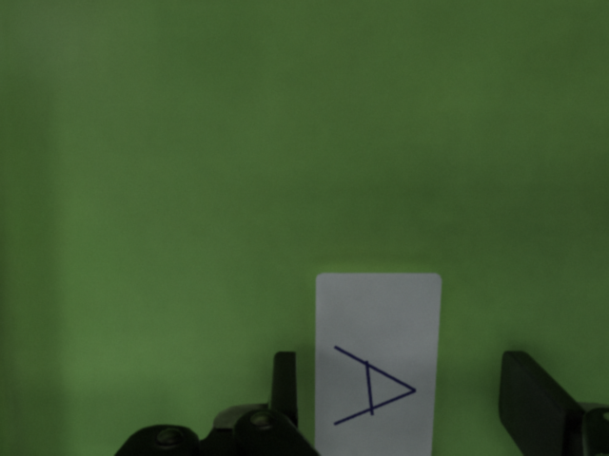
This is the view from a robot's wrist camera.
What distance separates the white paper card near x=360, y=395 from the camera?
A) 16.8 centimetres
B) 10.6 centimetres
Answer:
A
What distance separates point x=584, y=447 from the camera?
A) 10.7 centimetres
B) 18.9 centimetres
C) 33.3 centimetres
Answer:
A
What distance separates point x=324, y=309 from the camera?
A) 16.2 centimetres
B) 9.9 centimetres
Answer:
A
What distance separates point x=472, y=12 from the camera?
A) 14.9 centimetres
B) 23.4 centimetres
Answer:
A
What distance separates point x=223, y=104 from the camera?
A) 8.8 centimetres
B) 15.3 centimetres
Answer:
B
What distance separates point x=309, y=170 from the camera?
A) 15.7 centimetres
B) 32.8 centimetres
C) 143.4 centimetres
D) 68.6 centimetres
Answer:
A
